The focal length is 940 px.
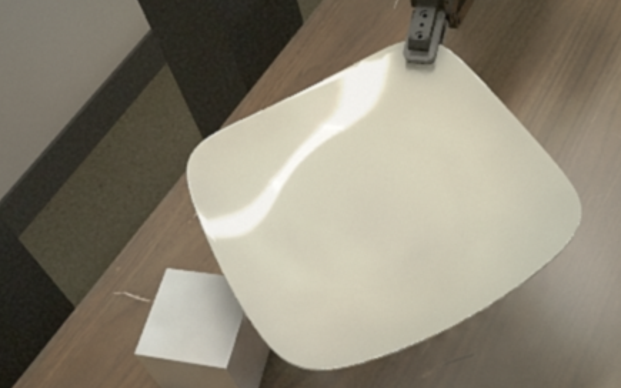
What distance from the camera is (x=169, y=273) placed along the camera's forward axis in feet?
2.119

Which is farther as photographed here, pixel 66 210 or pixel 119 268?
pixel 66 210

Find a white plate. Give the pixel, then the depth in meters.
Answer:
(337,173), 0.627 meters

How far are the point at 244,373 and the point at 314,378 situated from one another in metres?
0.053

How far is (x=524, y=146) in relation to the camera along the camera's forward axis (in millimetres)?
595

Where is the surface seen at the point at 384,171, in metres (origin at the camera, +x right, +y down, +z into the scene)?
(0.049, -0.015, 0.620)

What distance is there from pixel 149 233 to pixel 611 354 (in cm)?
35.9

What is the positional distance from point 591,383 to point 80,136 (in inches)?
60.57

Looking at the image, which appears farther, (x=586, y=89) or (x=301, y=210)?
(x=586, y=89)

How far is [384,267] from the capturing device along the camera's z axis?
1.892 ft

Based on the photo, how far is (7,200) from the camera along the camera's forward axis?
1.862 m

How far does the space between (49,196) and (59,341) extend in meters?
1.301

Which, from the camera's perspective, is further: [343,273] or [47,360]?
[47,360]

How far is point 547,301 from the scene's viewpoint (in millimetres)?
650

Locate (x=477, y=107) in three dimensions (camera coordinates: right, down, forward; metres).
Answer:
(0.110, -0.057, 0.623)

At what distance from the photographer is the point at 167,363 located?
61.3 centimetres

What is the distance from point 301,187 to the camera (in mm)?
625

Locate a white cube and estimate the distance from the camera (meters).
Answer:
(209, 347), 0.606 meters

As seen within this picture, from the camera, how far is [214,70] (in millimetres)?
1242
